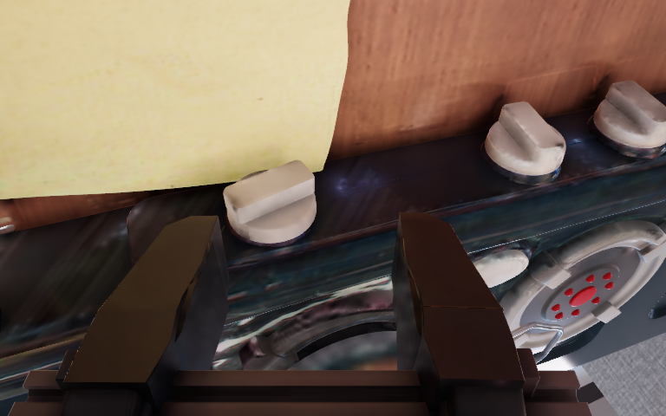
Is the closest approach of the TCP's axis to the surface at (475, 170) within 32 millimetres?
no
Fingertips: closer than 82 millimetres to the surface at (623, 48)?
no
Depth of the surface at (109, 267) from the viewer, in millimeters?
Roughly 153 millimetres.
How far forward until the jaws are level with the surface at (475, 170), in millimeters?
About 55 millimetres along the axis.
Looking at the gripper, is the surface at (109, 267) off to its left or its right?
Going by the photo, left.
